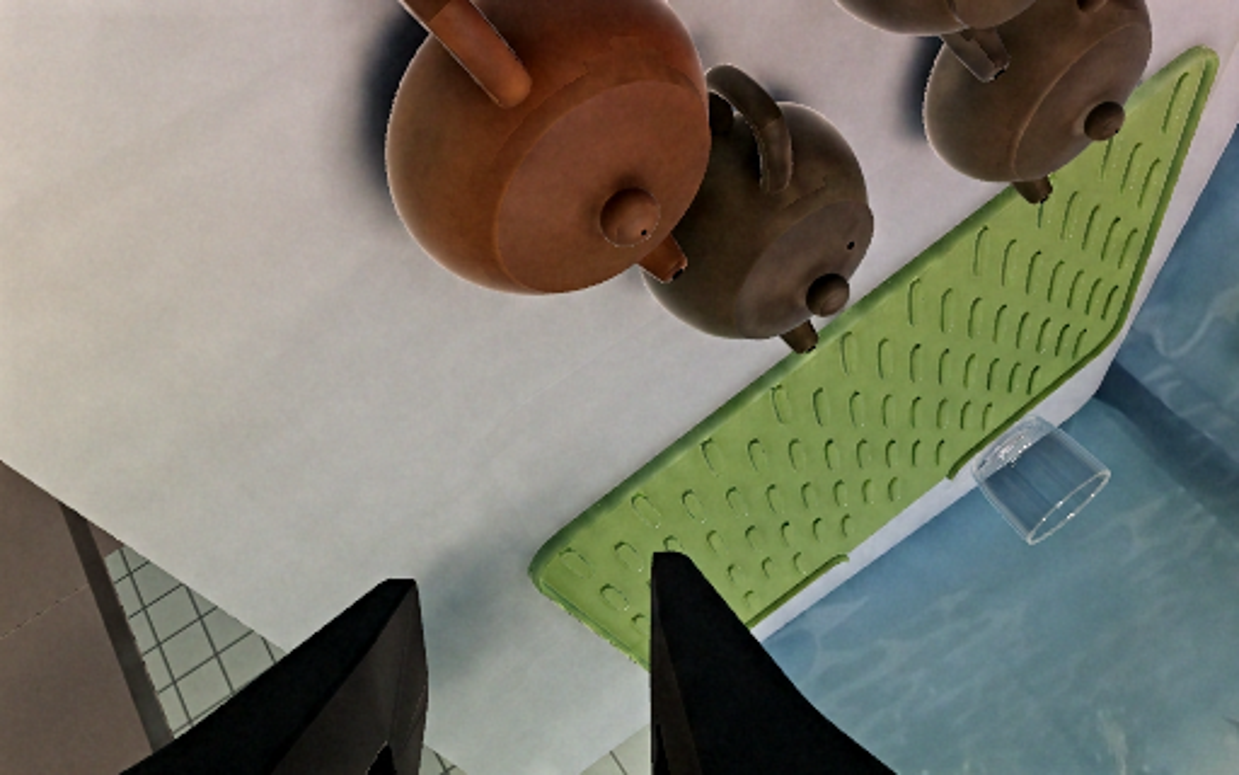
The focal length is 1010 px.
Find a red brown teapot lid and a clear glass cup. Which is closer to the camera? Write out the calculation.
Red brown teapot lid: at (560, 226), depth ≈ 22.5 cm
Clear glass cup: at (1039, 461), depth ≈ 70.4 cm
Compare the depths: 22.5 < 70.4
Closer to the camera: red brown teapot lid
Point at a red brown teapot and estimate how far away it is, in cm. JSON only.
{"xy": [492, 102], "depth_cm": 20.6}
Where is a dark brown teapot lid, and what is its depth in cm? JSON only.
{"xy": [1095, 90], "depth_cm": 32.5}
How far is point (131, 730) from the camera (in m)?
1.77
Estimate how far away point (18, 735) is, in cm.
159.1
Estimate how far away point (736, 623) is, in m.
0.07
